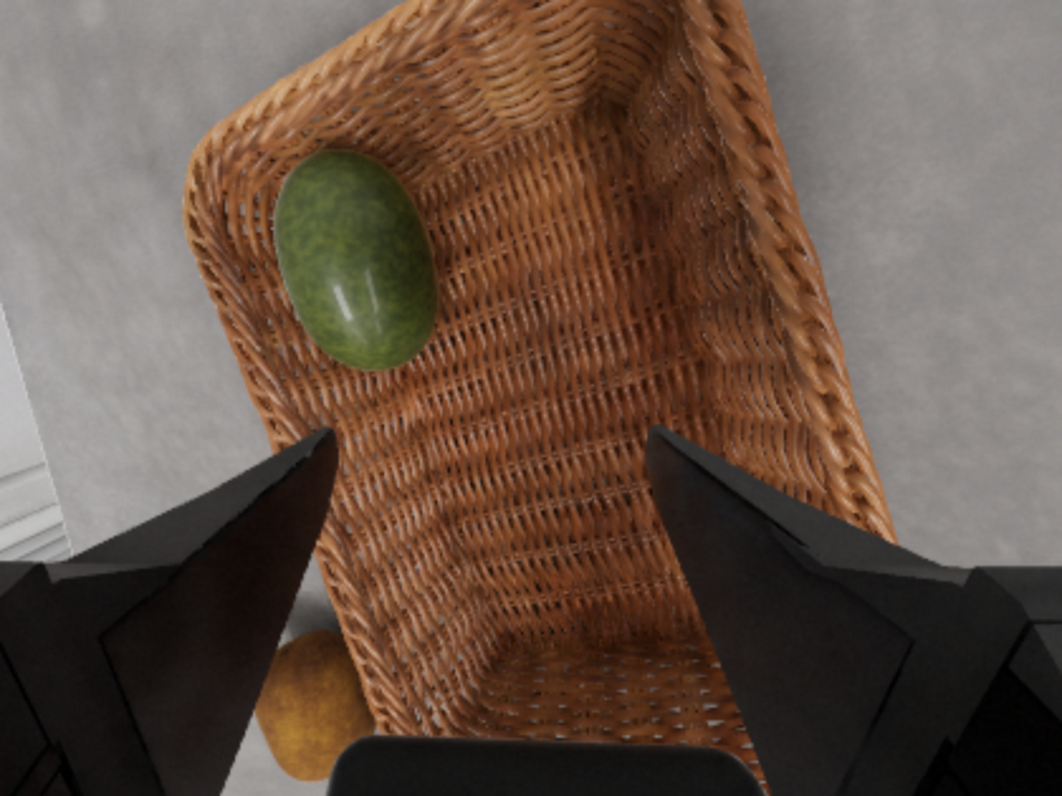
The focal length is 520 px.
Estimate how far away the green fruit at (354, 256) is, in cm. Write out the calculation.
Actual size ≈ 8.2 cm
Endpoints: (319, 151), (392, 368)
Apparent size = √((392 − 319)² + (368 − 151)²) = 229 px
Distance from the camera = focal length × actual size ÷ apparent size = 520 × 8.2 ÷ 229 = 18.6 cm
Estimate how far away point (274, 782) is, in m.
0.331
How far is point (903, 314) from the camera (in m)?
0.192
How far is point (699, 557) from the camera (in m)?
0.101
